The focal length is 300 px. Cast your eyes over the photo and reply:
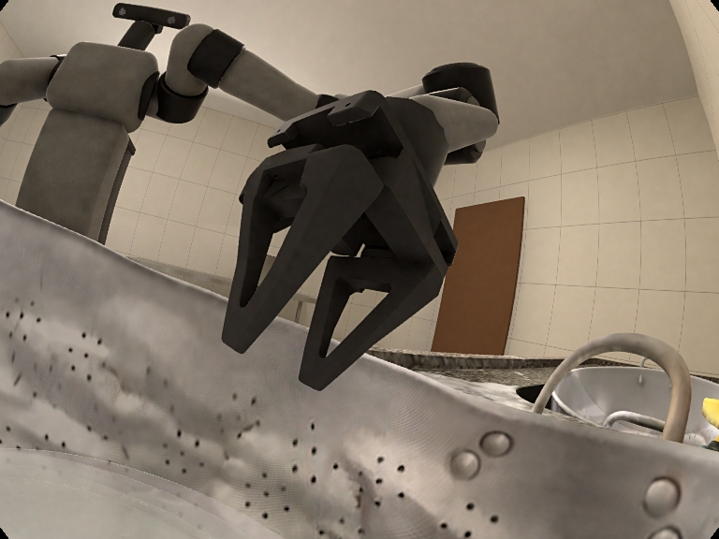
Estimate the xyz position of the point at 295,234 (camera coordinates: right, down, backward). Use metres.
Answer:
(-0.021, -0.011, -0.097)

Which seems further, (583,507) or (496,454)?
(496,454)

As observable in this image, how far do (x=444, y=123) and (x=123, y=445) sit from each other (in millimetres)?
301

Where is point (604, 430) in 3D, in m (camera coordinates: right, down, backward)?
(0.118, 0.078, -0.099)

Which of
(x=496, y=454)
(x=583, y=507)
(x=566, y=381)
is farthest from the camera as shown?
(x=566, y=381)

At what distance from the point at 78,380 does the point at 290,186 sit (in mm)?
211

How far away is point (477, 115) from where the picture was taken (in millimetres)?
166

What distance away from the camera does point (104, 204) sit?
38.5 cm

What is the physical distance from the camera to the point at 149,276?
193 mm

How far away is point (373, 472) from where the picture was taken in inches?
6.07

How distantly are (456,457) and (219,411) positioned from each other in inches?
6.31

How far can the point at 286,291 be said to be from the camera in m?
0.098

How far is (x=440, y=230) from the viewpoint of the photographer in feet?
0.498

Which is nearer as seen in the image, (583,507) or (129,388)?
(583,507)

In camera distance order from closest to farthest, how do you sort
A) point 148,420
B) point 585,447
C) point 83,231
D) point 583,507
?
1. point 583,507
2. point 585,447
3. point 148,420
4. point 83,231

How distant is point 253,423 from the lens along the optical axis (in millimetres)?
188

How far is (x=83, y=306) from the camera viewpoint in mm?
164

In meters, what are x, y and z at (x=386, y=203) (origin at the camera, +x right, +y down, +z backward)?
(0.010, -0.026, -0.116)

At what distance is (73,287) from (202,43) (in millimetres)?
378

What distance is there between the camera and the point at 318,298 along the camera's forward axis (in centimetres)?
16.3

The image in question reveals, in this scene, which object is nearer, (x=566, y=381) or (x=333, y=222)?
(x=333, y=222)

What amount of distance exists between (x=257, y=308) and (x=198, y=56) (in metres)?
0.447

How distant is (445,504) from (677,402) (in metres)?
0.134
